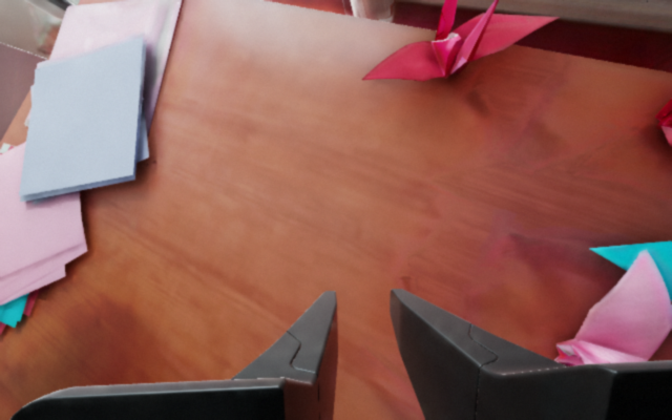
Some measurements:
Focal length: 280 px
Of the pair the teal origami crane at (x=618, y=257) and the red origami crane at (x=401, y=63), the one farther out is the red origami crane.
The camera's distance to the light blue paper sheet at (x=66, y=129) comes out to twenty-nine centimetres.
Looking at pixel (x=483, y=69) and pixel (x=629, y=348), what sits nearer the lens is pixel (x=629, y=348).
As the crow flies, the red origami crane at (x=401, y=63) to pixel (x=629, y=348) is twenty-one centimetres.
In this image, the depth of pixel (x=586, y=165) is roughly eighteen centimetres.
From the lens, pixel (x=18, y=345) is about twenty-seven centimetres away.
